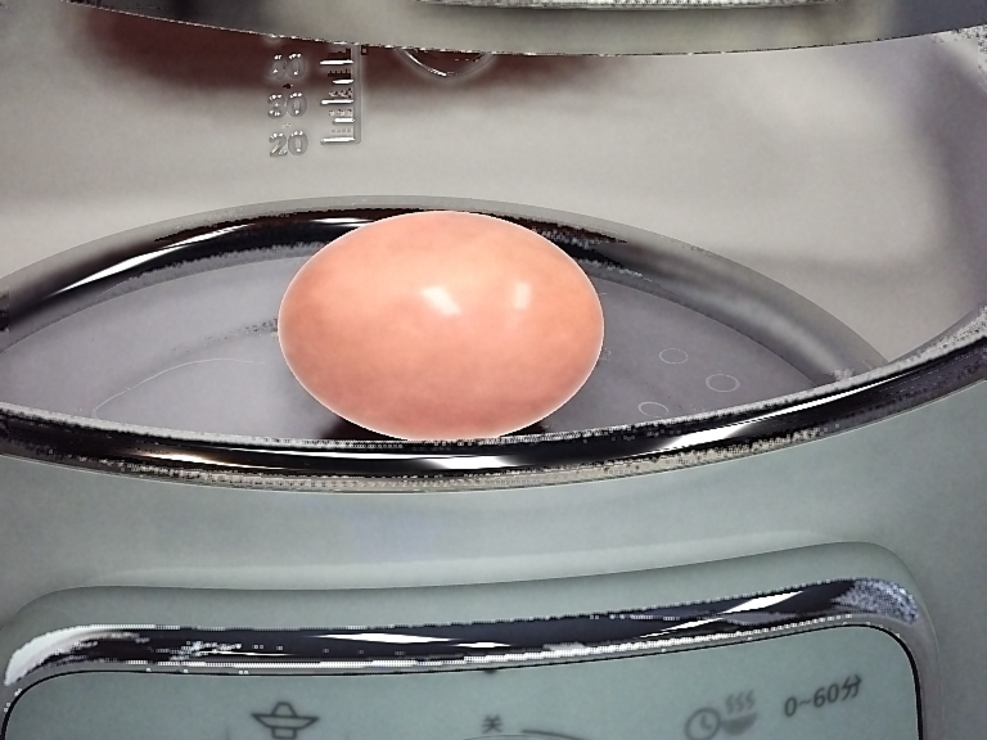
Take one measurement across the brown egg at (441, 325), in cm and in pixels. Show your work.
Actual span ~ 5.8 cm
Edge pixels: (277, 325), (603, 325)
Span in pixels = 603 - 277 = 326 px
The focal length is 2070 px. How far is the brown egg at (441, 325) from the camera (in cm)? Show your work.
Distance = focal length * actual span / span in pixels = 2070 * 5.8 / 326 = 36.8 cm
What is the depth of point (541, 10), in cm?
20.1
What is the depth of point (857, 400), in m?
0.230
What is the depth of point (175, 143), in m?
0.423
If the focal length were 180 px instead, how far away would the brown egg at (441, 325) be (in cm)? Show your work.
Distance = focal length * actual span / span in pixels = 180 * 5.8 / 326 = 3.2 cm
